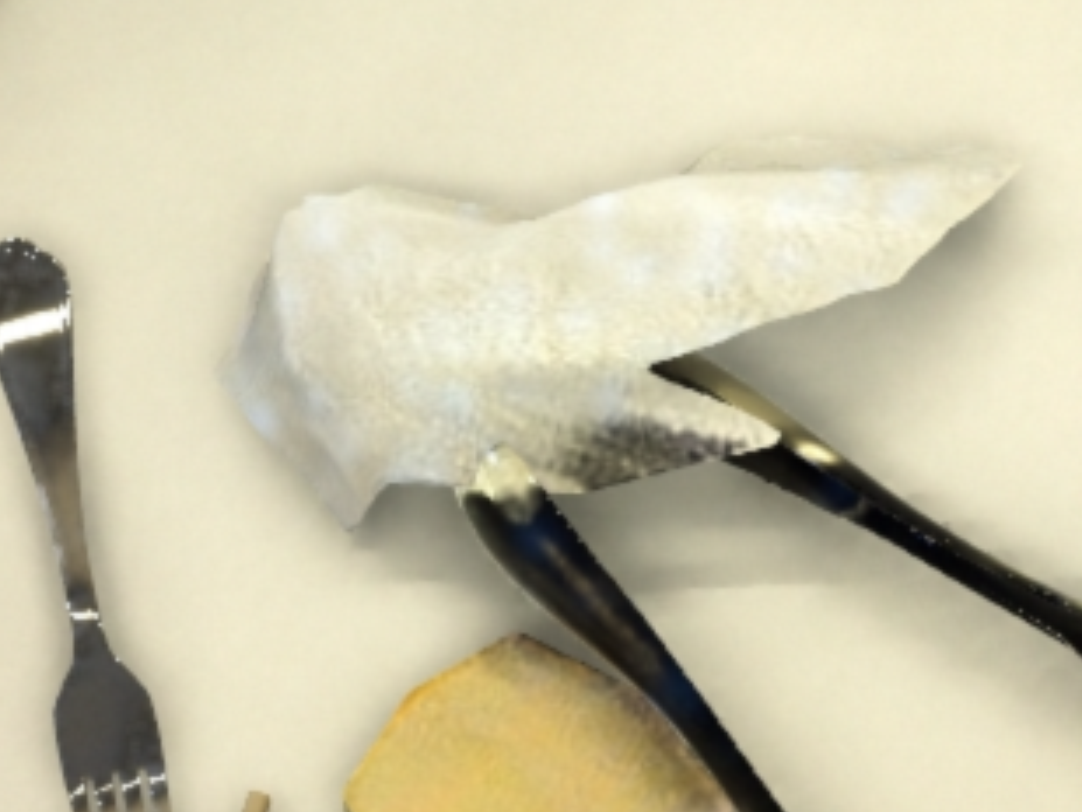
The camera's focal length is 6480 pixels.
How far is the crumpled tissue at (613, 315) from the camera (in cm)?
149.5
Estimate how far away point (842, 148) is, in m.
1.522
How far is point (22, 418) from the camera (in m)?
1.485
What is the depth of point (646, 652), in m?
1.430
